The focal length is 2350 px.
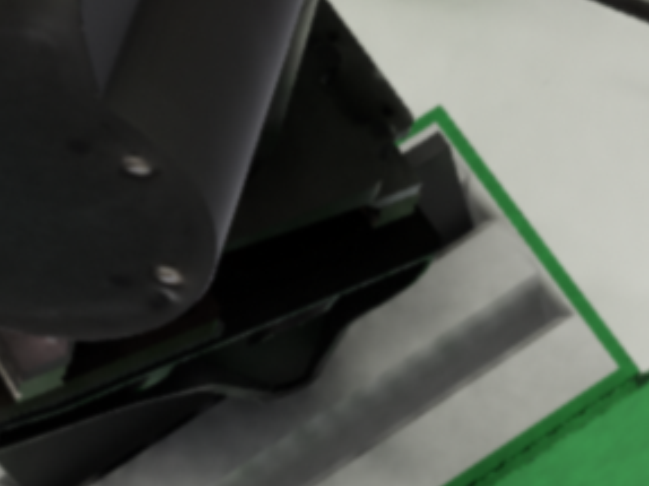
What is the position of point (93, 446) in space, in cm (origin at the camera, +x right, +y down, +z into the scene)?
(-5.2, 4.6, 53.3)

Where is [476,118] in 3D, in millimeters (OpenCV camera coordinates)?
(43, -35, 662)

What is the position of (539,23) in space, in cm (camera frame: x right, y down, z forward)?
(6.2, -6.3, 67.0)

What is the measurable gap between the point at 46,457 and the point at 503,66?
0.206 meters

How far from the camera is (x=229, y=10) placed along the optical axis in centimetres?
31.4

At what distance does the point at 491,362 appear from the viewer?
21.04 inches

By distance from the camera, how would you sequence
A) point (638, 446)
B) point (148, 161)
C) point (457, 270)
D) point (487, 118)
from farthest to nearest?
point (487, 118) → point (457, 270) → point (638, 446) → point (148, 161)

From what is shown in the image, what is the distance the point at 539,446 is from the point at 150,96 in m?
0.242

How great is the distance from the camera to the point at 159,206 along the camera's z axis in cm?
30.5

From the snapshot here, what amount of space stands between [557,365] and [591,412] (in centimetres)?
1.5

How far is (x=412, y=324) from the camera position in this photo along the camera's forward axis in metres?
0.539

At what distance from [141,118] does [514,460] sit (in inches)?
9.54

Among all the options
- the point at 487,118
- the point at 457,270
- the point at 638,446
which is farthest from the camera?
the point at 487,118

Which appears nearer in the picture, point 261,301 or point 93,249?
point 93,249

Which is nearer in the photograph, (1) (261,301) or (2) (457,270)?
(1) (261,301)

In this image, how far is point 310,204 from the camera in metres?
0.426

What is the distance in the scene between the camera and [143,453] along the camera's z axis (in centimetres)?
53.8

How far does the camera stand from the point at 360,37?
67.9 centimetres

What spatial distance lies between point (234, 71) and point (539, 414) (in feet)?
0.753

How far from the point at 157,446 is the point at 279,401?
3.0 cm

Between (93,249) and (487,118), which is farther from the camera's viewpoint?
(487,118)

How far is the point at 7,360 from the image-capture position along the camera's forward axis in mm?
405

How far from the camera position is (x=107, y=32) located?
29.1 centimetres
